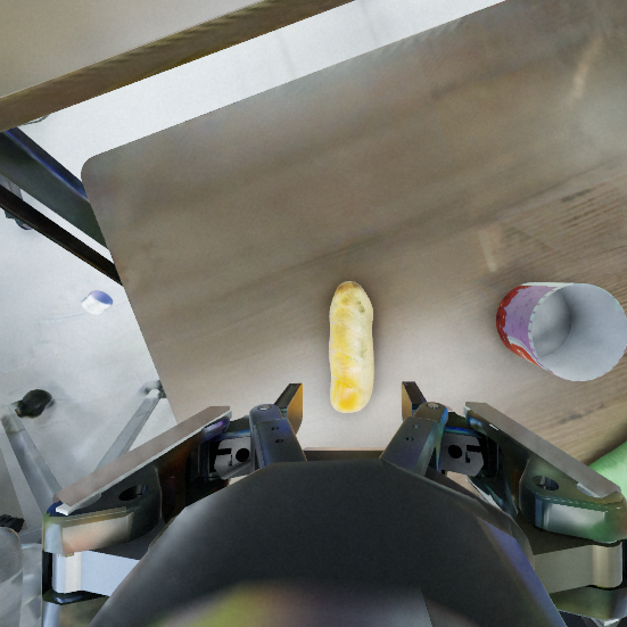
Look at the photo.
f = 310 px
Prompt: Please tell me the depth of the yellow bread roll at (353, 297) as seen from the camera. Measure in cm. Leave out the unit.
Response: 22.9

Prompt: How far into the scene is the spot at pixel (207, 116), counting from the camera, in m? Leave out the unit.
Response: 0.251

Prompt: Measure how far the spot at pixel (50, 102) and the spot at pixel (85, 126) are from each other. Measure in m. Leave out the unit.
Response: 1.130

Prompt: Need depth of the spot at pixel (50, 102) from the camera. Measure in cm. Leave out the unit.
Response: 14.3

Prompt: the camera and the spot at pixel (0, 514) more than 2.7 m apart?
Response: No

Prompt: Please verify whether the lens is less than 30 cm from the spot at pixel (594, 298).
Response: Yes

